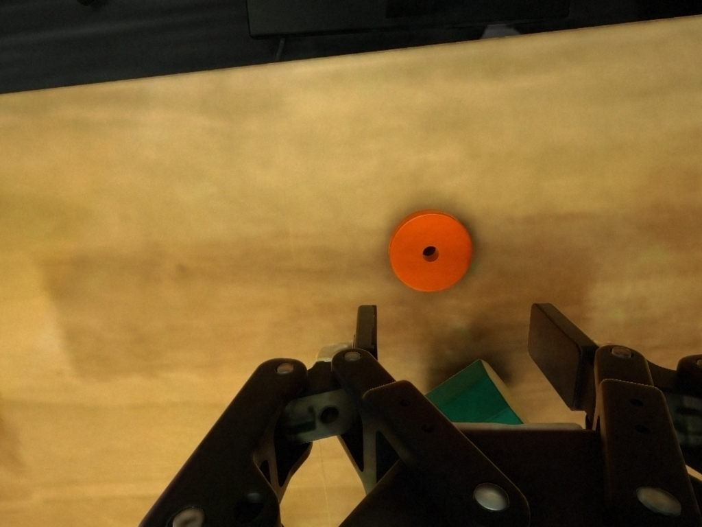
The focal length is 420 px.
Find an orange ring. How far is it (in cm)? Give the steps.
Location: (417, 237)
Endpoints: (388, 250), (472, 250)
Apparent size = 472 - 388 = 84 px
True size ~ 3.7 cm
Distance = focal length * true size / apparent size = 420 * 3.7 / 84 = 18.5 cm
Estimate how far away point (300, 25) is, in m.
0.730
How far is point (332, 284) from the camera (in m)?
0.204
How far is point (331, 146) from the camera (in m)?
0.185
